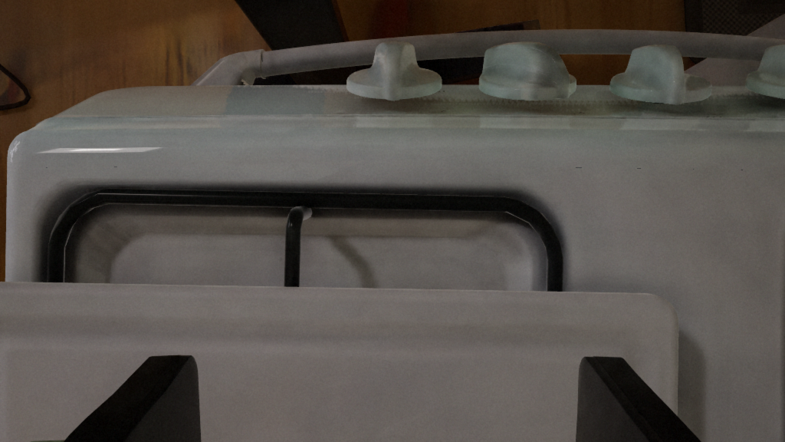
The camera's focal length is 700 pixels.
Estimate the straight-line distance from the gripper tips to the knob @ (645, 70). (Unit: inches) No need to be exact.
12in
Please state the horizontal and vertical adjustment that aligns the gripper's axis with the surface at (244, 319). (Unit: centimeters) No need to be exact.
Left 6cm / down 3cm
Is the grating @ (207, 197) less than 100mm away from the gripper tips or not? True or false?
False
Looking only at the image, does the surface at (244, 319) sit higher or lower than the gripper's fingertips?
Higher
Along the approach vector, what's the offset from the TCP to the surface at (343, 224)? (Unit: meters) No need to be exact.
0.21m
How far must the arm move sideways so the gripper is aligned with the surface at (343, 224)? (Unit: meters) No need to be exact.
Left 0.02m
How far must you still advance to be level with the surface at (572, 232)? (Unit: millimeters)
189mm
